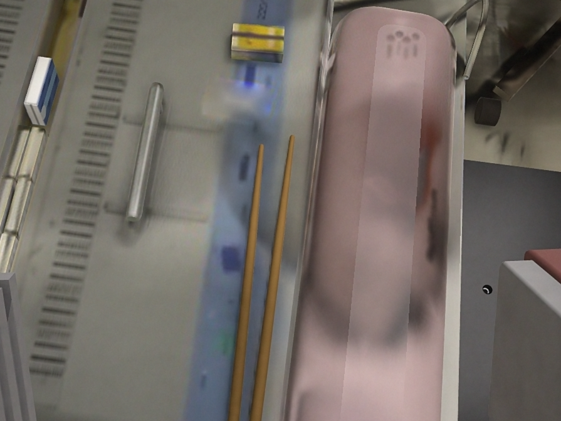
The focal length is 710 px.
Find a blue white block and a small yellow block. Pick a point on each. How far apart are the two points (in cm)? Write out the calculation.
Blue white block: at (37, 103), depth ≈ 45.9 cm
Small yellow block: at (259, 39), depth ≈ 47.4 cm
Offset across the image ≈ 15.0 cm
Depth offset = 47.4 - 45.9 = 1.5 cm
Distance = sqrt(offset across the image^2 + depth offset^2) = sqrt(15.0^2 + 1.5^2) = 15.1 cm
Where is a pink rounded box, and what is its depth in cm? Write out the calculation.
Location: (383, 335)
Opposite edges: (305, 243), (448, 249)
Size in pixels = sqrt((448 - 305)^2 + (249 - 243)^2) = 143 px
Physical size ≈ 8.7 cm
Distance = focal length * physical size / size in pixels = 710 * 8.7 / 143 = 43.2 cm
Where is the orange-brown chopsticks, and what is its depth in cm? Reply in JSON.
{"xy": [267, 326], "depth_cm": 40.4}
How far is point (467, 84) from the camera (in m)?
1.381
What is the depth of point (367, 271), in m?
0.415
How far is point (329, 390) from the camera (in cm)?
38.9
